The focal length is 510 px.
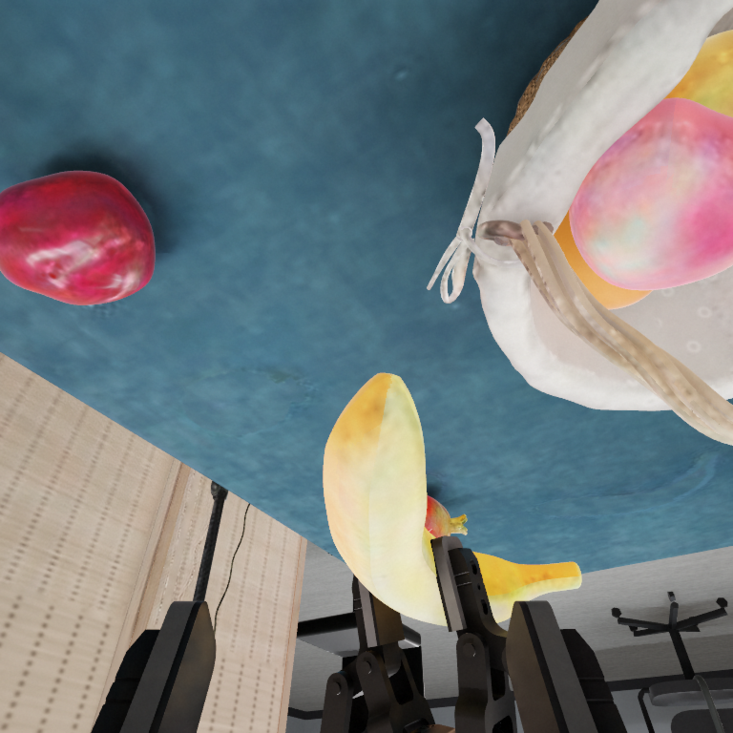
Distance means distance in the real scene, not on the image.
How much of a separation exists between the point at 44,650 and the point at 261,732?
567 millimetres

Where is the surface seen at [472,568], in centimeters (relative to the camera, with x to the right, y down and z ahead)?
(4.7, 9.0, 22.7)

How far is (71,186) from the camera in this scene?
0.274 metres

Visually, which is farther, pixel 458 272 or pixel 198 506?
pixel 198 506

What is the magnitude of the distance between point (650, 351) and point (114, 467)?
112.5 cm

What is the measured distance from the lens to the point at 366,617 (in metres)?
0.233

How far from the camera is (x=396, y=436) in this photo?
5.66 inches

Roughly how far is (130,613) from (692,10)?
1.174 metres

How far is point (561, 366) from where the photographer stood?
28.1 cm

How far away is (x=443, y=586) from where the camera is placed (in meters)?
0.217

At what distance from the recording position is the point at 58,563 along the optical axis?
2.981 feet

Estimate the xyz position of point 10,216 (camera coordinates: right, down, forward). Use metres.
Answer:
(-0.184, -0.077, 0.263)

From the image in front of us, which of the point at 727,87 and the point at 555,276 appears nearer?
the point at 555,276

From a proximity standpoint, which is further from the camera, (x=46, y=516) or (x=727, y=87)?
(x=46, y=516)

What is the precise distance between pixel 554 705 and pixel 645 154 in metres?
0.179

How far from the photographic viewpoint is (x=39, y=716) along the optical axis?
80.8cm

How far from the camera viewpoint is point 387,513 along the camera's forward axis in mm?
160
